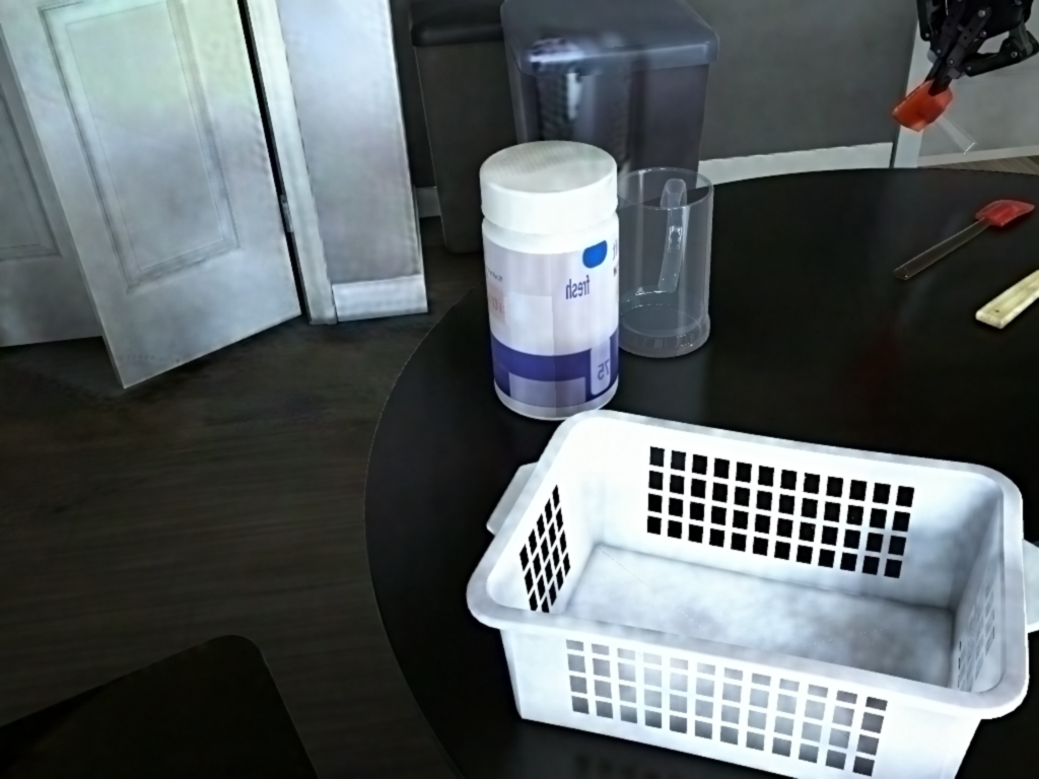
the white lidded plastic canister @ (542, 361)_width (mm): 107
the white lidded plastic canister @ (542, 361) real-world length (mm): 228
distance from camera to the red utensil @ (916, 114) (mm): 1008
the small red scraper @ (997, 208) depth from viewpoint (mm): 1121
